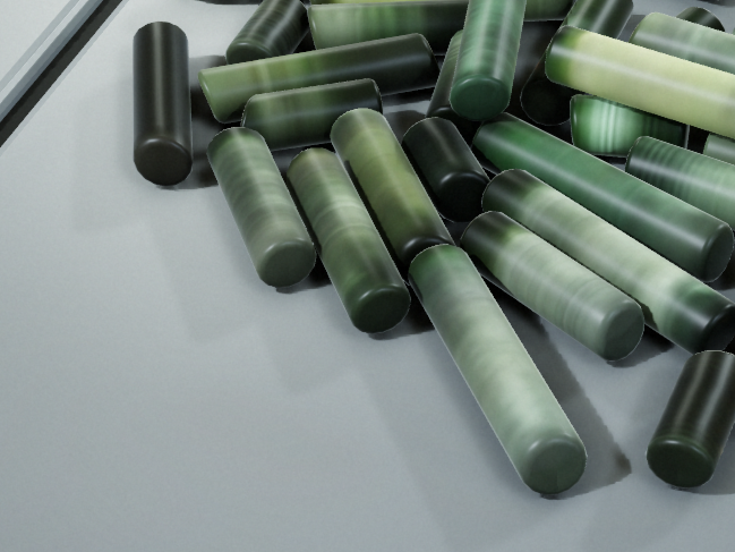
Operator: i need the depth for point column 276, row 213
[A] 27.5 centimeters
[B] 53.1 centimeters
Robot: A
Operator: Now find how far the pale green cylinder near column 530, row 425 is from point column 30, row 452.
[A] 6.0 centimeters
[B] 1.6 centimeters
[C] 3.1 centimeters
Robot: A
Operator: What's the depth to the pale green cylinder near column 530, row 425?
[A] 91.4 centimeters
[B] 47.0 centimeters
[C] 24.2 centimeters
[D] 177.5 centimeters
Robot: C
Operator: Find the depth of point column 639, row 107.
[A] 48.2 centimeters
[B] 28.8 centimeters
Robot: B
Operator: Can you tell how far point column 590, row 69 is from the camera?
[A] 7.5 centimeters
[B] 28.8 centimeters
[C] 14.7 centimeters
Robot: B
